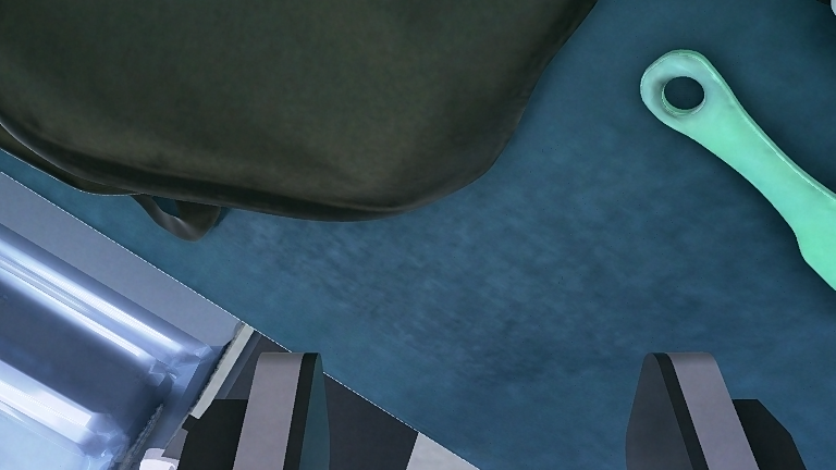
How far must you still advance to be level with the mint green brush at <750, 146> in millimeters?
213
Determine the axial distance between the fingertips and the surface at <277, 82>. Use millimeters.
240
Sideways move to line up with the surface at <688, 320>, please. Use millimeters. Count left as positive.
-121
